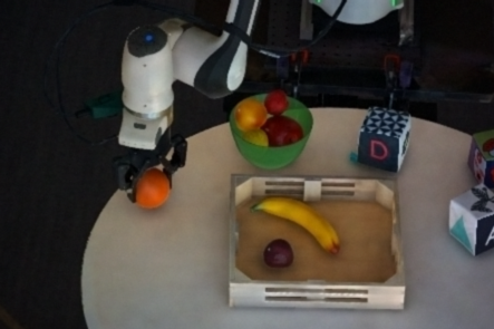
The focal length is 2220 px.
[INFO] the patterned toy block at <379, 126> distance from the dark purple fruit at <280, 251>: 1 foot.
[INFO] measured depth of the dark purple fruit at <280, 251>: 13 feet.
